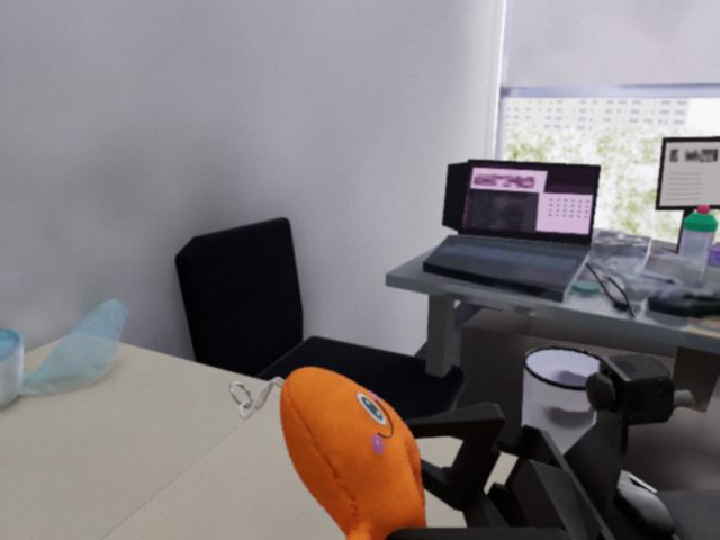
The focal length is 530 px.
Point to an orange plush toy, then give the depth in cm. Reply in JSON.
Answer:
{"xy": [365, 492], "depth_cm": 22.3}

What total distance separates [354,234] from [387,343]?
0.591 metres

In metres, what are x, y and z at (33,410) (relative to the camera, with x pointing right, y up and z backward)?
(-0.398, -0.171, -0.649)

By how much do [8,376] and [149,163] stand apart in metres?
0.444

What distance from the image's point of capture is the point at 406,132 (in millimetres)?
2018

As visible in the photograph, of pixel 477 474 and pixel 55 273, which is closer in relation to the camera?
pixel 477 474

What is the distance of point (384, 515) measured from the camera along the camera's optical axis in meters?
0.225

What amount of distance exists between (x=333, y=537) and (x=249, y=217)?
878mm

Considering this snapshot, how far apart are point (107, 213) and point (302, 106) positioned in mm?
636

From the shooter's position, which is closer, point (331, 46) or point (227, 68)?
point (227, 68)

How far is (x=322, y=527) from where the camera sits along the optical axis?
1.550ft

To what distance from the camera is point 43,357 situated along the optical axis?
30.75 inches

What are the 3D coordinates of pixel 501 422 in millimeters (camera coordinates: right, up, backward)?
(81, -88, -307)

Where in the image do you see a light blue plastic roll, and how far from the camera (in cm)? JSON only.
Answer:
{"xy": [73, 361], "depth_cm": 71.6}

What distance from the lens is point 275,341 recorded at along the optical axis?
1349mm

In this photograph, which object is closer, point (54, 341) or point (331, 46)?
point (54, 341)

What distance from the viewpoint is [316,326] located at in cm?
159.4

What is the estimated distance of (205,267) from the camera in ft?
3.520

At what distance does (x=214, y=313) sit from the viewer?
1117 mm
